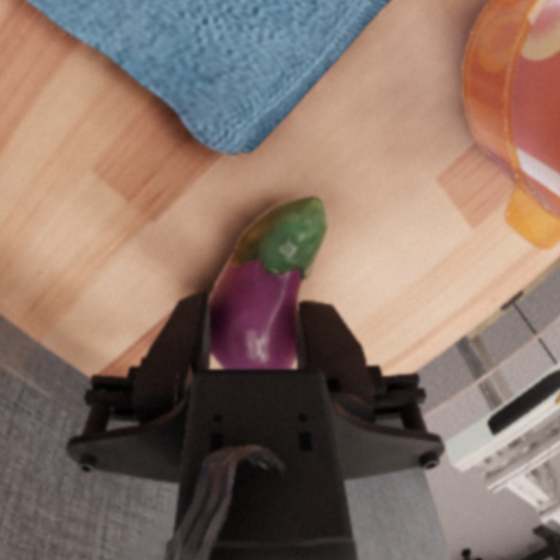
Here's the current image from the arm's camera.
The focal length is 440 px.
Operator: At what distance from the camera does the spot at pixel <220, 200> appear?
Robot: Looks like 15.0 cm.
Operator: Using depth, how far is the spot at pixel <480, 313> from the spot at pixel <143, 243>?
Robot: I'd say 15.2 cm.
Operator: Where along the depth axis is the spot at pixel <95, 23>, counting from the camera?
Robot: Looks like 10.5 cm.
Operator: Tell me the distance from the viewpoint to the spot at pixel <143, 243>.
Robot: Maybe 15.7 cm.
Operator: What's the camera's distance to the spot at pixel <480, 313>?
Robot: The camera is 19.1 cm from the spot at pixel <480, 313>.
